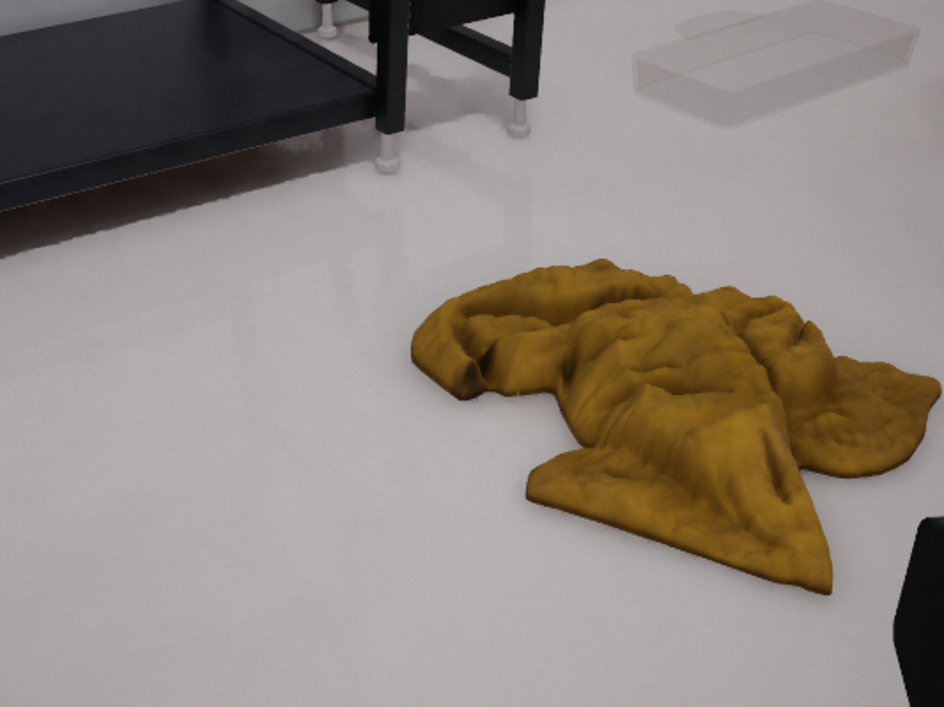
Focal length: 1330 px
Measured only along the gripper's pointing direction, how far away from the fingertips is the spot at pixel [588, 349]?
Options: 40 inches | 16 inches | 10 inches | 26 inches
10 inches
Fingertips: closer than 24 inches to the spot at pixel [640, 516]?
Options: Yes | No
Yes
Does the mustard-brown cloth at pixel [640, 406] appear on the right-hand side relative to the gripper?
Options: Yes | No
Yes
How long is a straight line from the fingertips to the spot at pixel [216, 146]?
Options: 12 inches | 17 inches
17 inches
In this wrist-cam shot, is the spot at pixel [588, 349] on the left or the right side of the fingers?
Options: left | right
right
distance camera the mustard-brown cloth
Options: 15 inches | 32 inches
15 inches
